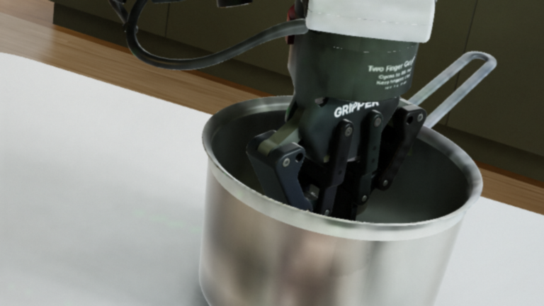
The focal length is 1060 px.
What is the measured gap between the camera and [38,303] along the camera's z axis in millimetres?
649

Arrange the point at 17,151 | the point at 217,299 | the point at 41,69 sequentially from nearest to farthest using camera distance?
1. the point at 217,299
2. the point at 17,151
3. the point at 41,69

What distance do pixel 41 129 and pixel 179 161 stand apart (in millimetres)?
118

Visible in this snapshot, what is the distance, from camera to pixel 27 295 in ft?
2.150

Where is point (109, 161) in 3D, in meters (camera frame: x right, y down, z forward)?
(-0.128, 0.006, 0.836)

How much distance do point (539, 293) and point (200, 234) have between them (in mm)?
245

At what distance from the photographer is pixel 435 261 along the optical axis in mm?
626

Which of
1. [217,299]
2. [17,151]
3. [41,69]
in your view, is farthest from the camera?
[41,69]

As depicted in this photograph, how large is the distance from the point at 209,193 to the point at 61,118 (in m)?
0.289

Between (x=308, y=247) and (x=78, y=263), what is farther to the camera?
(x=78, y=263)

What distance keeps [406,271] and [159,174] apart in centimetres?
27.8

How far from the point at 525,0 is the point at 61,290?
207.0cm

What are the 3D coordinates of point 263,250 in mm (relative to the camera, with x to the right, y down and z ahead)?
(-5, 56, 608)

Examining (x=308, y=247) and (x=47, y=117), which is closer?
(x=308, y=247)

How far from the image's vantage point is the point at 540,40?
8.405 ft

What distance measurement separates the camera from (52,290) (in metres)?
0.664

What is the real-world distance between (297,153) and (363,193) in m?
0.079

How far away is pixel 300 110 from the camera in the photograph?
0.623 meters

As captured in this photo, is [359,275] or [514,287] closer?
[359,275]

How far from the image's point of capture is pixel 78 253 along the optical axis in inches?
27.84

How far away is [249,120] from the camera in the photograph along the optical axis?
27.94 inches

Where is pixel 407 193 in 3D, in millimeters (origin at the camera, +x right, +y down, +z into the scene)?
(93, 28, 730)

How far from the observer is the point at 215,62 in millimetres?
567
